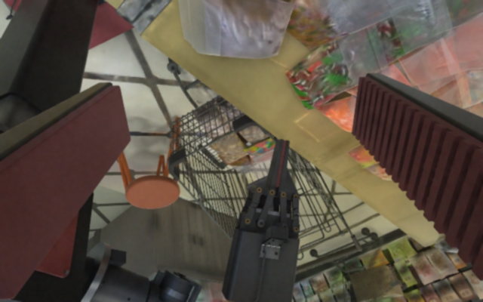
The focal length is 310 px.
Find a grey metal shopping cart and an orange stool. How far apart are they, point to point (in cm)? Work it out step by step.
Grey metal shopping cart: at (178, 156), depth ~ 101.1 cm
Orange stool: at (137, 193), depth ~ 154.7 cm
Gap across the image ~ 37.1 cm
Depth gap = 154.7 - 101.1 = 53.6 cm
Straight-line distance = sqrt(gap across the image**2 + depth gap**2) = sqrt(37.1**2 + 53.6**2) = 65.2 cm
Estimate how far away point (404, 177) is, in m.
0.08
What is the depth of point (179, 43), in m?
0.53
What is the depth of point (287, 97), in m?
0.67
